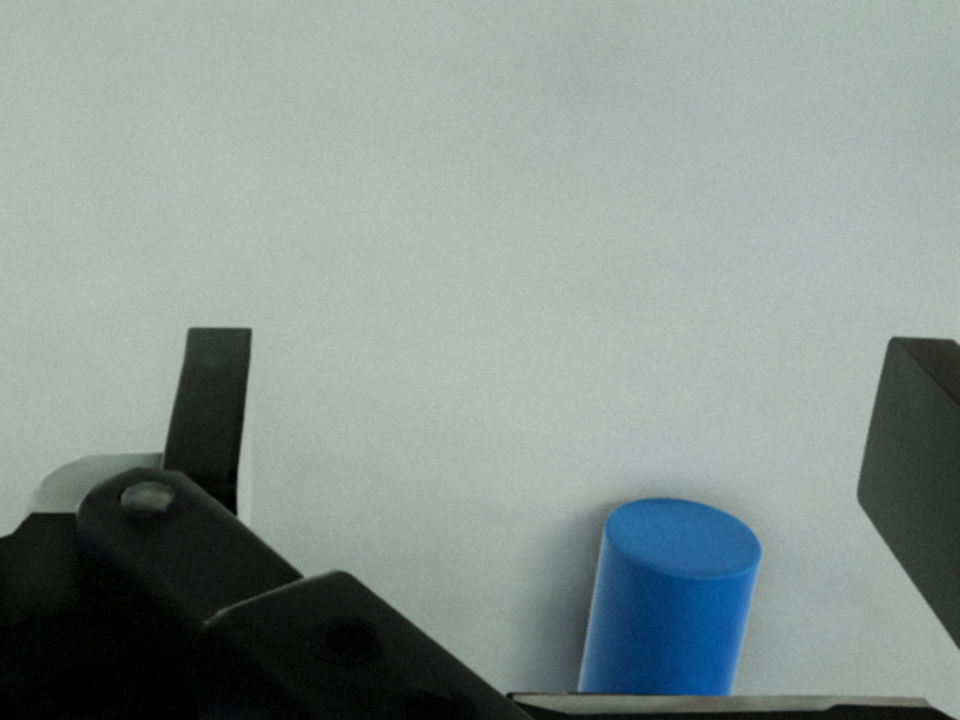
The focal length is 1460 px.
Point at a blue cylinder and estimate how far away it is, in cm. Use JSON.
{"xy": [699, 577], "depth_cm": 26.6}
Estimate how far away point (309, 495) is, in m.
0.291
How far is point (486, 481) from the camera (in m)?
0.291
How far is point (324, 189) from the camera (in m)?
0.264
